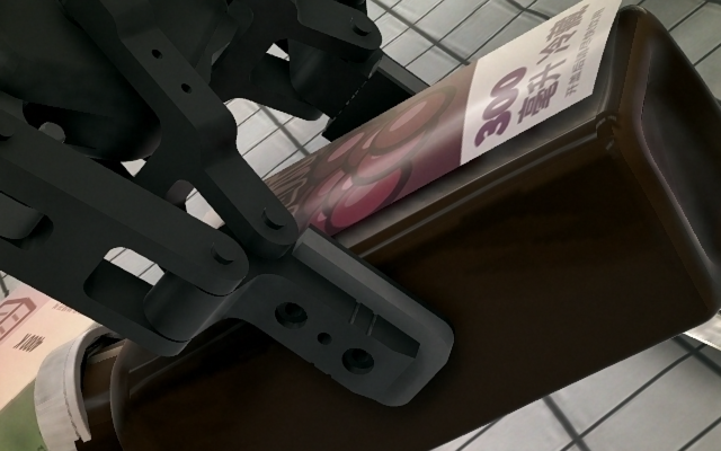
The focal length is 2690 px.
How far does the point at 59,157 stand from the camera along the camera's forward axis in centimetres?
49.1

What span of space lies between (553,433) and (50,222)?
0.334 m

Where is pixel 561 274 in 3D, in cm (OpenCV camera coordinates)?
(3.9, 0.9, 51.6)

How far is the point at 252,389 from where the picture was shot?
0.548 metres

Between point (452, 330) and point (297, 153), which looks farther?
point (297, 153)

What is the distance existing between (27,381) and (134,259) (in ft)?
1.117

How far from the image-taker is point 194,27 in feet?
1.780

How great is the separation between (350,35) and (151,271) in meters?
0.623

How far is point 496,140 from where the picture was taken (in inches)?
20.49

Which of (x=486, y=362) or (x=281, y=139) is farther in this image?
(x=281, y=139)

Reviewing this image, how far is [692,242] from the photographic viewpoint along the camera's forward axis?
51.0 centimetres

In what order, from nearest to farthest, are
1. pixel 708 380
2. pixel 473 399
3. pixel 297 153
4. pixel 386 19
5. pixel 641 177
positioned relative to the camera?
pixel 641 177
pixel 473 399
pixel 708 380
pixel 297 153
pixel 386 19

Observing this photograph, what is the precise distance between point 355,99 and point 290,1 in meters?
0.030

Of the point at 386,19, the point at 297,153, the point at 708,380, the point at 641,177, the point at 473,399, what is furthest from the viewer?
the point at 386,19

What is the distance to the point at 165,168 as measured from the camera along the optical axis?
0.518 metres

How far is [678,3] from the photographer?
1.042 meters

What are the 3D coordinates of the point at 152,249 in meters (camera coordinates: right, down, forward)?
(-0.038, 0.004, 0.493)

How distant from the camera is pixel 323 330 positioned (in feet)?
1.706

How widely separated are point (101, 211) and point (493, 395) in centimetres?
9.5

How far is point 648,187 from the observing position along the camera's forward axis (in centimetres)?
50.3

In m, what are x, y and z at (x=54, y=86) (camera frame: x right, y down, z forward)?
(-0.058, -0.026, 0.509)

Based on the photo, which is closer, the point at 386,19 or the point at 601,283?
the point at 601,283

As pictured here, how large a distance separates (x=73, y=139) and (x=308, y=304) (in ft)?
0.185
